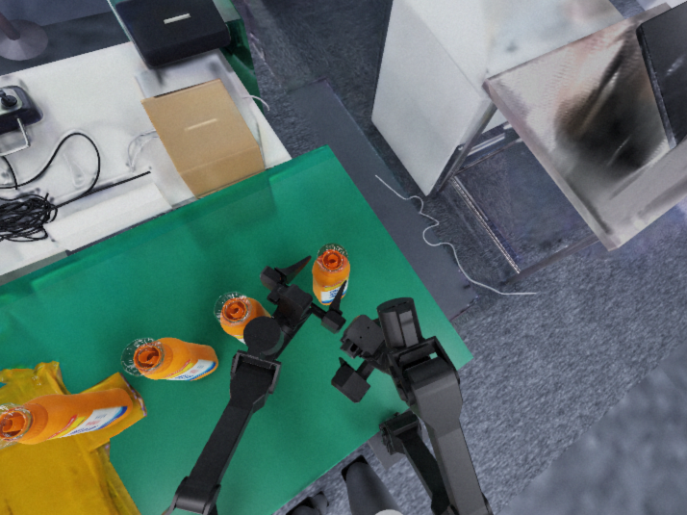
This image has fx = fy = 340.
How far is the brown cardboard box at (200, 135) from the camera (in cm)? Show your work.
Actual span ~ 21.4 cm
Endpoints: (167, 153), (241, 115)
Span in the image = sqrt((241 - 167)**2 + (153 - 115)**2) = 83 px
Depth = focal length * actual span / span in the image = 340 * 21.4 / 83 = 87.7 cm
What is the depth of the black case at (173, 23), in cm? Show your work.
Actual span ~ 27.5 cm
Endpoints: (130, 36), (218, 10)
Span in the image = sqrt((218 - 130)**2 + (36 - 10)**2) = 92 px
Depth = focal length * actual span / span in the image = 340 * 27.5 / 92 = 101.6 cm
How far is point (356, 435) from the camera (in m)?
0.856
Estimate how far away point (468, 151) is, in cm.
159.4
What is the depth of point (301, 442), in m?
0.829
